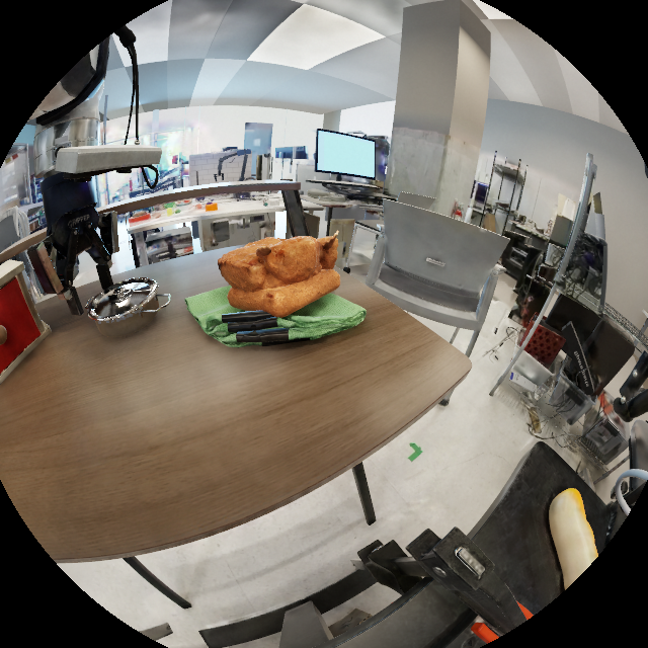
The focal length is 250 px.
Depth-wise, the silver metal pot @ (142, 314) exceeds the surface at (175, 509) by 12.0 centimetres.
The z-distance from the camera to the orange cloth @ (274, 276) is 21.7 centimetres.
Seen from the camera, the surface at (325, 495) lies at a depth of 69.2 centimetres.
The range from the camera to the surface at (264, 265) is 21.5 centimetres.
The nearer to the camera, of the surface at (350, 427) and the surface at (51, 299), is the surface at (350, 427).
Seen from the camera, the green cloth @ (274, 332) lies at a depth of 21.8 centimetres.
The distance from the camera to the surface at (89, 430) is 12.2 centimetres.
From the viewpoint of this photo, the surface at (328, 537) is 57.1 centimetres away.
